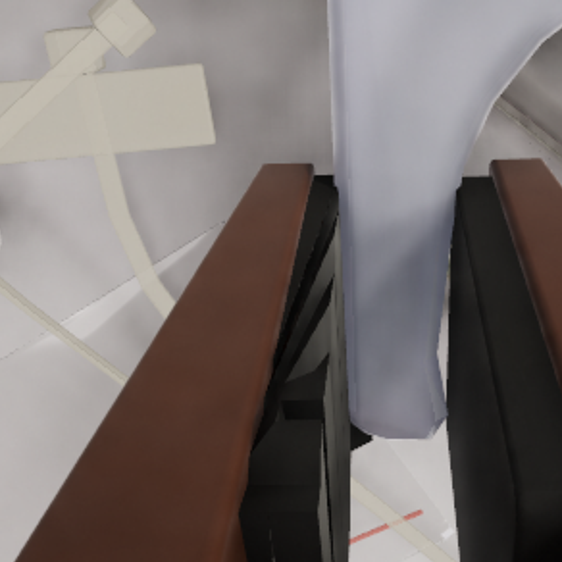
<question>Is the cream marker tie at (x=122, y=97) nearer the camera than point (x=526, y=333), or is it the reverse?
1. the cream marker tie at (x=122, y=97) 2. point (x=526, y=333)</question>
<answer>2</answer>
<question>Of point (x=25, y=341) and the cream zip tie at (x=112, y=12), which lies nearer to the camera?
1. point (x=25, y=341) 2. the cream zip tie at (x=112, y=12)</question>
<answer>2</answer>
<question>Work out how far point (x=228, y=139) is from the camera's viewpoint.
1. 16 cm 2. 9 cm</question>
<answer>2</answer>
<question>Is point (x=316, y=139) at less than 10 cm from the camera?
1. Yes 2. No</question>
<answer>1</answer>
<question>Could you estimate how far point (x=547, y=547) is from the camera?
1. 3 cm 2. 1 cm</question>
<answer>1</answer>
